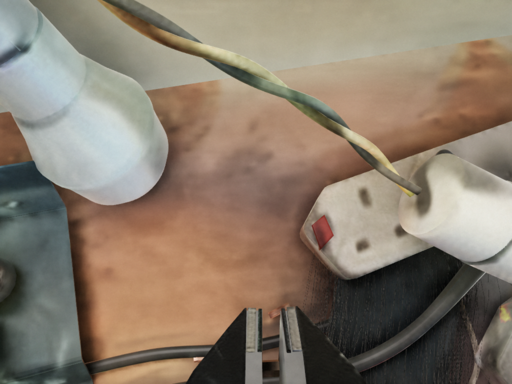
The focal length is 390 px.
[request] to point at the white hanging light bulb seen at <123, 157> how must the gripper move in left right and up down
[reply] left 64 mm, up 52 mm
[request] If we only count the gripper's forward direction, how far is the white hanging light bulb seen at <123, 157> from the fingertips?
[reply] 58 mm
